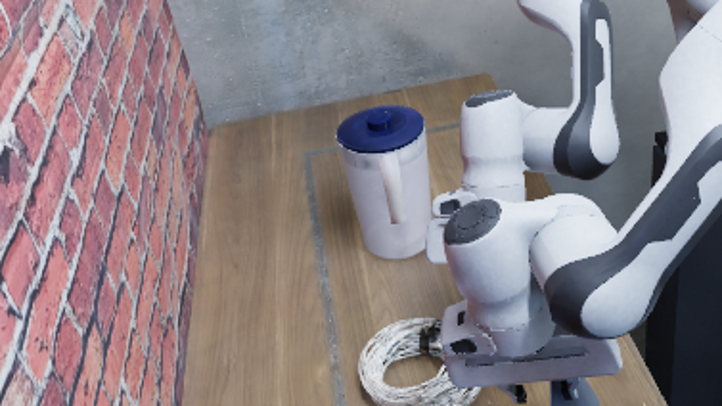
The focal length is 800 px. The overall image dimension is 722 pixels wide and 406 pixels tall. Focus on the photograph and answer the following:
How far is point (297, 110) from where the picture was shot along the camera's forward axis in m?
2.115

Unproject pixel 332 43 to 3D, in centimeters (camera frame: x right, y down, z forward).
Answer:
(-7.5, -40.3, 201.9)

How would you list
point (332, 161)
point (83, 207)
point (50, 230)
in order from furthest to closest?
point (332, 161)
point (83, 207)
point (50, 230)

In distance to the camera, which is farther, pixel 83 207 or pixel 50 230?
pixel 83 207

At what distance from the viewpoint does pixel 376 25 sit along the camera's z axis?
2005 mm

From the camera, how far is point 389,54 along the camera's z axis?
2055 millimetres

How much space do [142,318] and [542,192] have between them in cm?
85.7

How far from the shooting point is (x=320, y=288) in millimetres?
1555

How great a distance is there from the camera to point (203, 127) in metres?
2.034

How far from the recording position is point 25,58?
3.141ft

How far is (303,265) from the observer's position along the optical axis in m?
1.615

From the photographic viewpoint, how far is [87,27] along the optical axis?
3.976 feet

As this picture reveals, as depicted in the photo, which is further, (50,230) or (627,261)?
(50,230)

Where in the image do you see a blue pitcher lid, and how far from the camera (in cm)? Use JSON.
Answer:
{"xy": [401, 121], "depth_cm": 147.2}

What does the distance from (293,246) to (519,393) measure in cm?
69.2

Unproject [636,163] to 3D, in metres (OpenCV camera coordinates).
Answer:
(0.730, -0.112, 2.325)

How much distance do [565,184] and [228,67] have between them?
3.249 feet

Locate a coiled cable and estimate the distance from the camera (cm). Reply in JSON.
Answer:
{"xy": [405, 403], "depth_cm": 127.2}

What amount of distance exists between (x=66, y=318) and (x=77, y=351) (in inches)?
1.72
